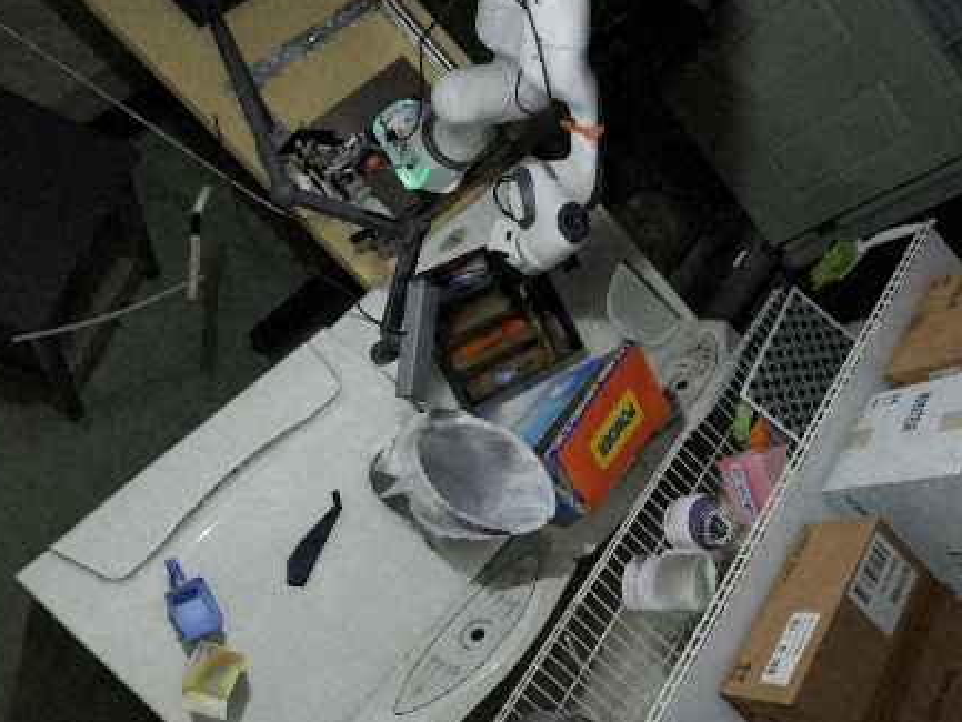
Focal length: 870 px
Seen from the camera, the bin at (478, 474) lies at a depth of 1.6 metres.
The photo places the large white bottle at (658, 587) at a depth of 1.4 metres.
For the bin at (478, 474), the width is 0.3 metres.
